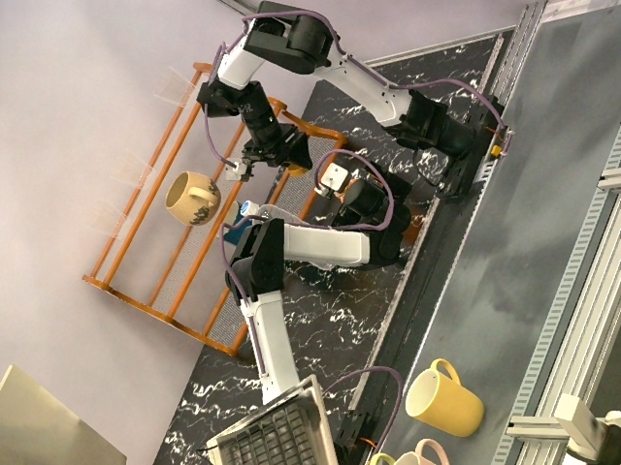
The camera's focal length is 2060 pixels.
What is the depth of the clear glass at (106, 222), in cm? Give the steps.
Actual span ≈ 5.5 cm
Endpoints: (100, 232), (116, 209)
Span in the image = √((116 − 100)² + (232 − 209)²) = 28 px
Distance from the camera = focal length × actual span ÷ span in the image = 2060 × 5.5 ÷ 28 = 404.6 cm
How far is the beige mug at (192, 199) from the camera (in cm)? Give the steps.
Actual span ≈ 10.5 cm
Endpoints: (181, 222), (205, 175)
Span in the image = √((205 − 181)² + (222 − 175)²) = 53 px
Distance from the camera = focal length × actual span ÷ span in the image = 2060 × 10.5 ÷ 53 = 408.1 cm
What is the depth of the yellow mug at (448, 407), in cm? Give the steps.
Actual span ≈ 12.4 cm
Endpoints: (417, 376), (473, 432)
Span in the image = √((473 − 417)² + (432 − 376)²) = 79 px
Distance from the camera = focal length × actual span ÷ span in the image = 2060 × 12.4 ÷ 79 = 323.3 cm
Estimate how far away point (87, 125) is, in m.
4.168
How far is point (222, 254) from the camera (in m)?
3.418
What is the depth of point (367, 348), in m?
3.659
